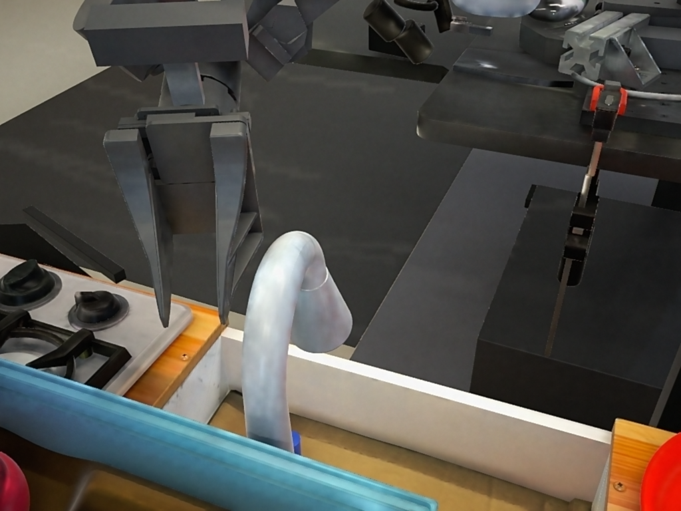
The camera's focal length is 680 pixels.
**I want to know how far the gray faucet located at (316, 307) is from the camera. Roughly is fine. Don't use digits.**
One foot

**I want to know how far the stove knob located at (33, 285) is from the camera. Roughly is fine. Don't use digits.**
Two feet

**I want to know how far the surface at (535, 174) is from the camera. Roughly is fine. Don't use digits.**
Six feet

**I want to know how far the surface at (433, 275) is from the camera. Roughly is fine. Don't use digits.**
Five feet

**I want to know how far the surface at (50, 230) is from the camera. Roughly is fine. Don't use digits.**
Five feet

**I want to know how far the surface at (334, 118) is from the camera. Roughly is fine. Don't use digits.**
Seven feet

**I want to know how far the gray faucet located at (316, 307) is from the stove knob located at (33, 285). Roughly is fine. Don't use digits.**
One foot

